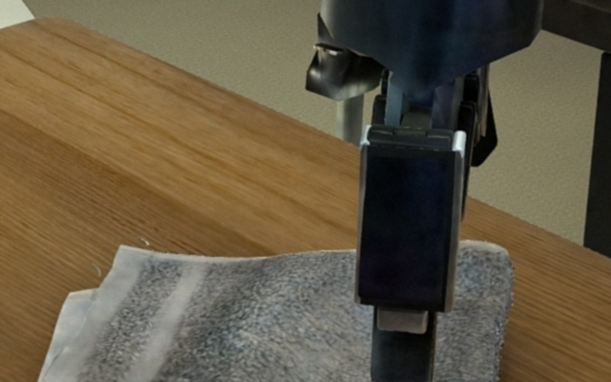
Taking depth into account, pixel x=255, y=338 and pixel x=467, y=296 are nine centimetres apart.
The distance from the camera to pixel x=411, y=206 is sixty centimetres.
The image puts pixel x=255, y=338 at a depth of seventy-two centimetres.
Measured point to point, pixel x=411, y=206 and pixel x=116, y=284 are twenty centimetres apart.
The distance between the lens and pixel x=392, y=107 is sixty-two centimetres.
In the real scene, pixel x=66, y=308 and pixel x=392, y=107 are separated by twenty-one centimetres, point to point.
